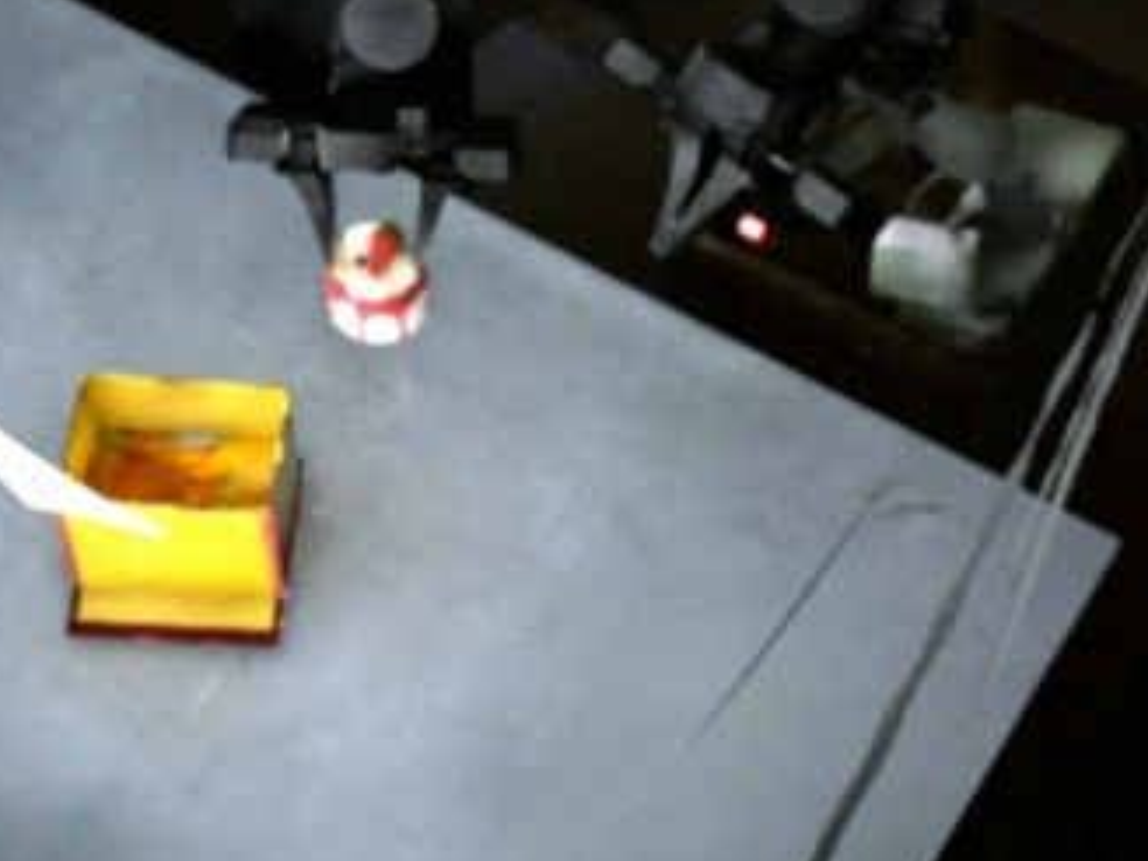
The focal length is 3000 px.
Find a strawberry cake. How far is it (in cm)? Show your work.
Location: (372, 278)
Edge pixels: (368, 224), (385, 342)
Size in pixels = sqrt((385 - 368)^2 + (342 - 224)^2) = 119 px
Actual size ≈ 7.9 cm
Distance = focal length * actual size / size in pixels = 3000 * 7.9 / 119 = 199.2 cm
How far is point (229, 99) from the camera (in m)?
2.17
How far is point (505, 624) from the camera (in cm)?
196.5
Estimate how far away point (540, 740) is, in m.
1.92
